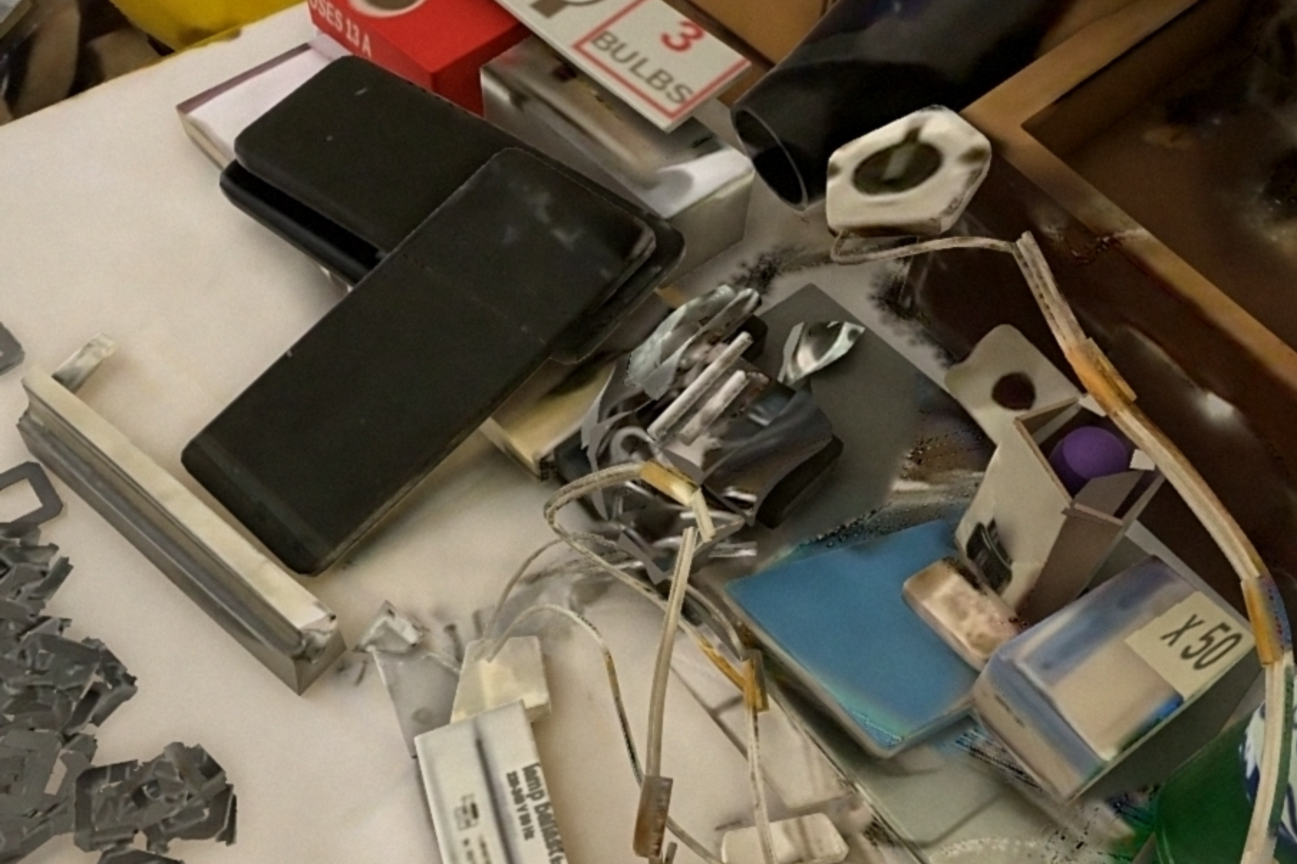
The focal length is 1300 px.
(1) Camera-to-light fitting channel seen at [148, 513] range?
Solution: Around 42.7 centimeters.
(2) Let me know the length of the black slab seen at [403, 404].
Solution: Around 16.6 centimeters.
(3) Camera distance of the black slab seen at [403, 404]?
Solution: Around 44.4 centimeters.
